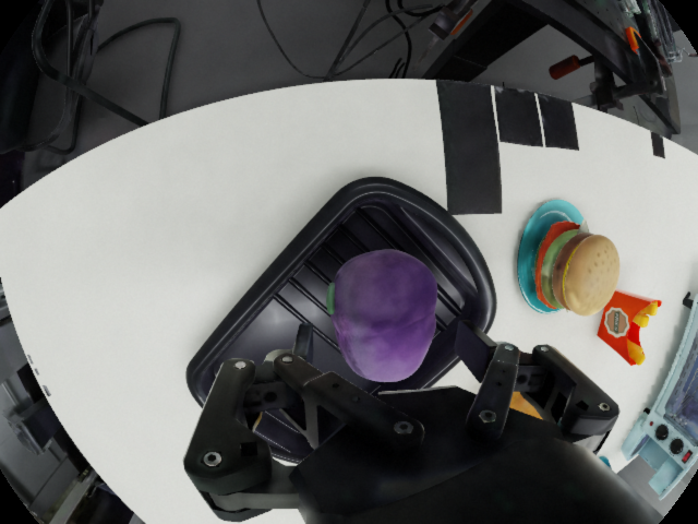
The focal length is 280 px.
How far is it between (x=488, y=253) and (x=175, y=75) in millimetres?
1255

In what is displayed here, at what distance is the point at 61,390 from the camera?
0.735ft

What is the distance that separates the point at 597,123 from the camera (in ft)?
0.603

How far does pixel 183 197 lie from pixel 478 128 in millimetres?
234

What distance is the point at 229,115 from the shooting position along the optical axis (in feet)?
0.571

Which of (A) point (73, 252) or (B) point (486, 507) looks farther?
(A) point (73, 252)

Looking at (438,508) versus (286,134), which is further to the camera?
(286,134)

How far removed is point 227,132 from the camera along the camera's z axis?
177mm

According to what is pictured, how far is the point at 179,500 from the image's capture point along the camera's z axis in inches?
10.88

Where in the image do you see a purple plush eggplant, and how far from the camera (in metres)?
(404, 289), 0.148 metres

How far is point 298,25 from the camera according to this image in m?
0.792

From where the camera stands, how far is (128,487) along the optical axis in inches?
10.85

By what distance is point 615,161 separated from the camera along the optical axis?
0.634 ft

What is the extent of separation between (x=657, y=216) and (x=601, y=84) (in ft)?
0.658

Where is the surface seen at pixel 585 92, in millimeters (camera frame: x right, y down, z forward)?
(1207, -867, 873)

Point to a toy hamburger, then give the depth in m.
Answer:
(587, 269), 0.146 m

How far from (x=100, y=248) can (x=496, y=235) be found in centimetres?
35.1

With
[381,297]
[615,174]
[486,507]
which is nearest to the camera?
[486,507]

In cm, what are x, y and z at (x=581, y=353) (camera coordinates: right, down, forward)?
(28.1, 11.0, 24.2)
